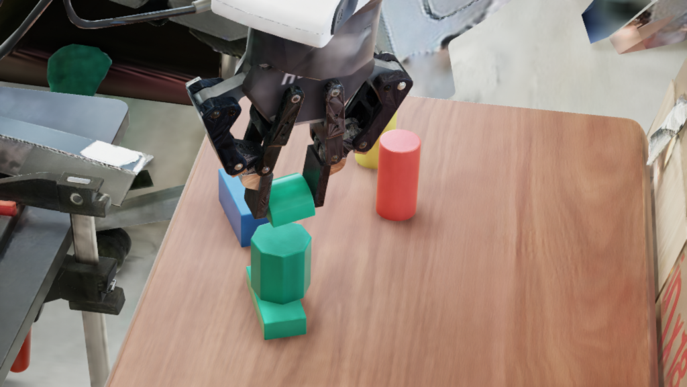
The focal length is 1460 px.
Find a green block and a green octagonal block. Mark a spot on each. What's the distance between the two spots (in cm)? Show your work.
Green block: at (275, 321), depth ≈ 94.4 cm
Green octagonal block: at (291, 268), depth ≈ 94.2 cm
Difference in the image plane ≈ 3.6 cm
Depth difference = 94.4 − 94.2 = 0.2 cm
Straight-line distance = √(difference in the image plane² + depth difference²) = √(3.6² + 0.2²) = 3.6 cm
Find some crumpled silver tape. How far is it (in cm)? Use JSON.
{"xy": [666, 134], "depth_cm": 112.6}
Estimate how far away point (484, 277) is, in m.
1.011
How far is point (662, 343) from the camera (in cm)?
100.2
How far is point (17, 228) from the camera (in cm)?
110.7
